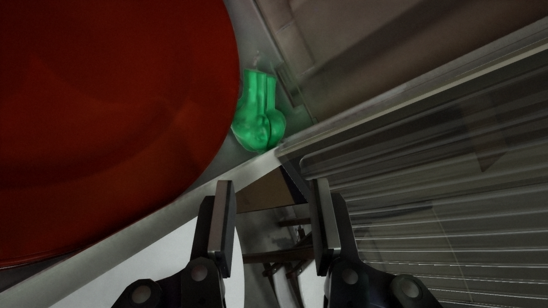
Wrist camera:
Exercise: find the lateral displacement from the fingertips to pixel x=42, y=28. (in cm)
Left 13.5 centimeters.
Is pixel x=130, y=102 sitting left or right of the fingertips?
Left.
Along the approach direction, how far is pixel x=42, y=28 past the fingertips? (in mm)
86 millimeters.
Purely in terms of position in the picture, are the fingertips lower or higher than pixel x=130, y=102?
Lower.
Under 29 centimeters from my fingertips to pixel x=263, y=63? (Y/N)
Y.
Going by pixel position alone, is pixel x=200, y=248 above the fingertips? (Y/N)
N.
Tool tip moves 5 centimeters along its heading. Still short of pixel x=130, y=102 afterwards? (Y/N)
Y.
